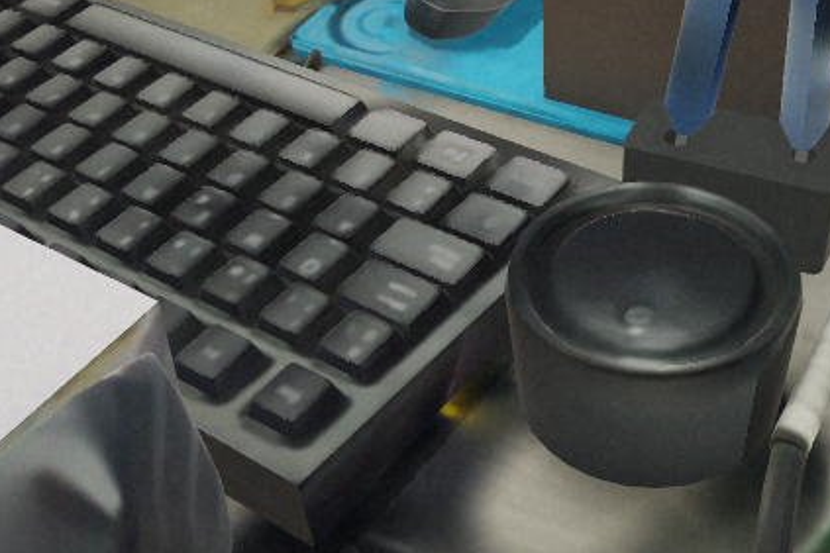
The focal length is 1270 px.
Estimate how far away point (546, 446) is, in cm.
30.5
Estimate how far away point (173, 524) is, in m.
0.240
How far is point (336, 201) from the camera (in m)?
0.345
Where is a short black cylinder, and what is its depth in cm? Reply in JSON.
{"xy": [622, 355], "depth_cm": 27.2}
